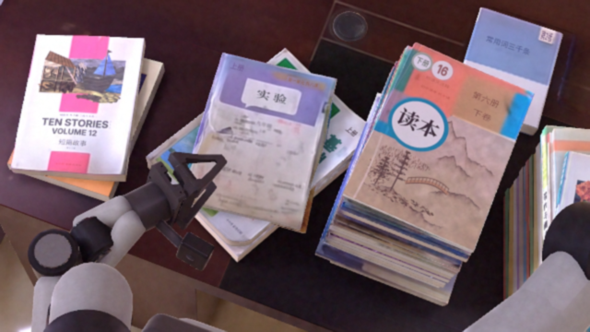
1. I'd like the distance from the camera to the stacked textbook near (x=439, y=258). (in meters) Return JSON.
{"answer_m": 1.47}
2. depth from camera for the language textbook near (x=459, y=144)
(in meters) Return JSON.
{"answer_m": 1.48}
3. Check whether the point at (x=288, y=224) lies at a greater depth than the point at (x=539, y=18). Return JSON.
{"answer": false}
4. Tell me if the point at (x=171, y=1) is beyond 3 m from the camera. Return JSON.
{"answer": false}
